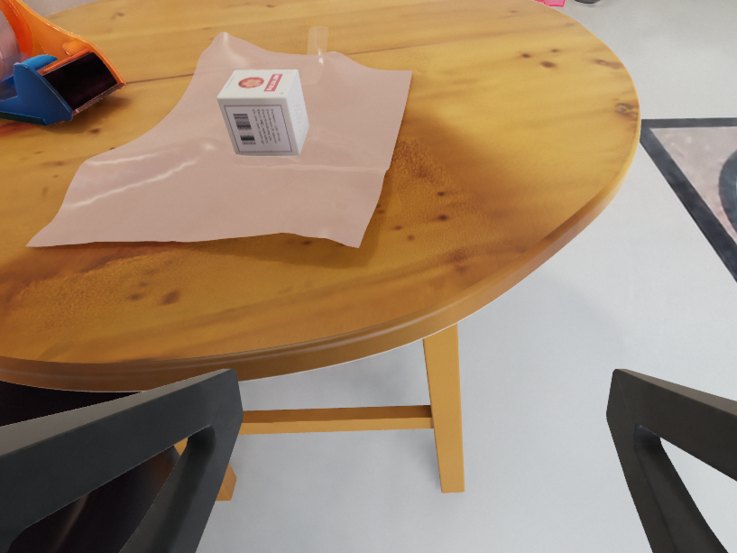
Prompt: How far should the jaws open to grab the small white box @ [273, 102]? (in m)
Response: 0.059 metres.

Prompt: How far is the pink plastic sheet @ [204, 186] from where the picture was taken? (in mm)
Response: 301 millimetres.

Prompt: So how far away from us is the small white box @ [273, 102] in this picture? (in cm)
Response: 30.0 centimetres.

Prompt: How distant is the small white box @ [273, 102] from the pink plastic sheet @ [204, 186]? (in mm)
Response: 69 millimetres.

